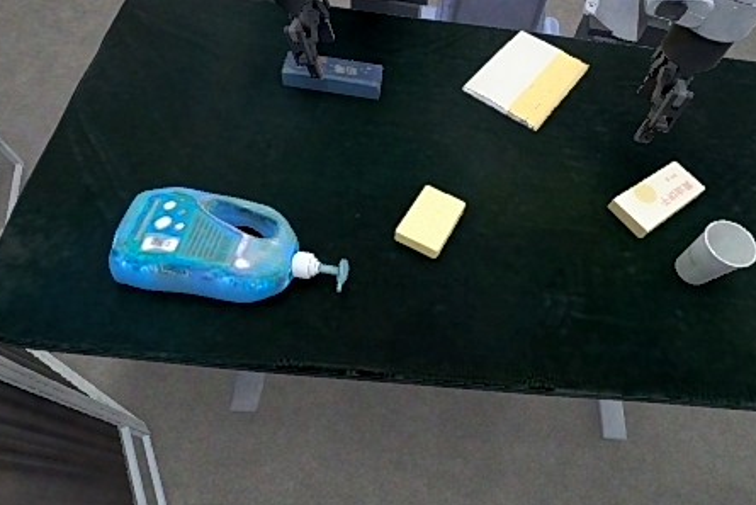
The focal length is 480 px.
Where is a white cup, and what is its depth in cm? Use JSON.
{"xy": [722, 238], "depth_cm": 70.8}
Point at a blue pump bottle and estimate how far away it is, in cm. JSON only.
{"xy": [206, 261], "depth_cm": 60.6}
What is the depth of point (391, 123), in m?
0.823
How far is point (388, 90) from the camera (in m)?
0.857
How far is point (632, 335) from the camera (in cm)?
68.4
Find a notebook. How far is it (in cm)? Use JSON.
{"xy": [500, 84], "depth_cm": 87.9}
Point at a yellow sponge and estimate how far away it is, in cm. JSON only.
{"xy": [422, 233], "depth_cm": 69.8}
